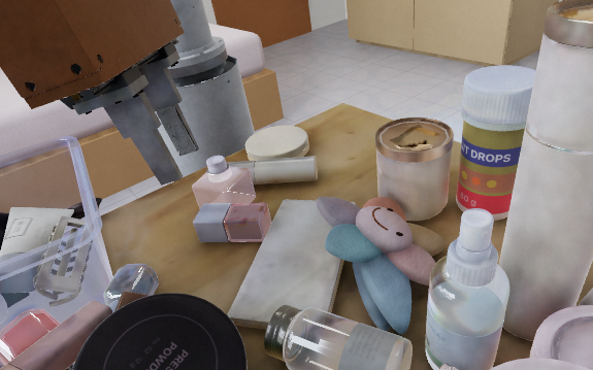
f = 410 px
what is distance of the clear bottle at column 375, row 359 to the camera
206 mm

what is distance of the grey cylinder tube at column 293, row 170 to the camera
413 mm

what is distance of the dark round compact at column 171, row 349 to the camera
232 mm

